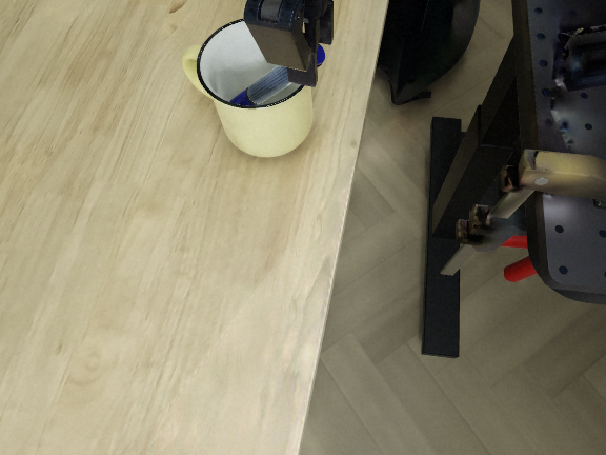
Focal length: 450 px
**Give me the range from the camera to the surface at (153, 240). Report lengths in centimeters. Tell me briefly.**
That's 40.3 cm.

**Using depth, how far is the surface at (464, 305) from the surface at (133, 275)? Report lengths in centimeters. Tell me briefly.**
Roughly 84.1 cm.

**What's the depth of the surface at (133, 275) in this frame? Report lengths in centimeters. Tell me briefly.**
Roughly 39.1 cm from the viewpoint.

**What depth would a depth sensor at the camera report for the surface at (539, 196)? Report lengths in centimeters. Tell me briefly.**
It's roughly 31.6 cm from the lens.

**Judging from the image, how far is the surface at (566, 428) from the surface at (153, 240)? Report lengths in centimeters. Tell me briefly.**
Close to 95.3 cm.

